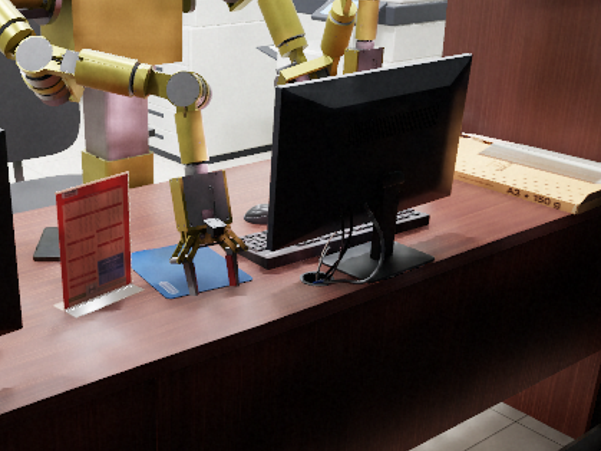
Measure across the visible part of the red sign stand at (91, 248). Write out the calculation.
True span ~ 21.8 cm
Edges: (83, 183), (100, 307)
Apparent span = sqrt((100 - 83)**2 + (307 - 183)**2) = 125 px
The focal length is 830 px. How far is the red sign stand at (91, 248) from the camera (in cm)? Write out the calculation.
Distance from the camera = focal length * true span / apparent span = 830 * 21.8 / 125 = 144.8 cm
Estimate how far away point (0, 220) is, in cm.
108.6
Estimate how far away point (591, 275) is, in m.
2.021
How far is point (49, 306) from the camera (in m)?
1.417
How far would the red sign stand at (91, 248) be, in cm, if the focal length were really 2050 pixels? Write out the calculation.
Distance from the camera = focal length * true span / apparent span = 2050 * 21.8 / 125 = 357.5 cm
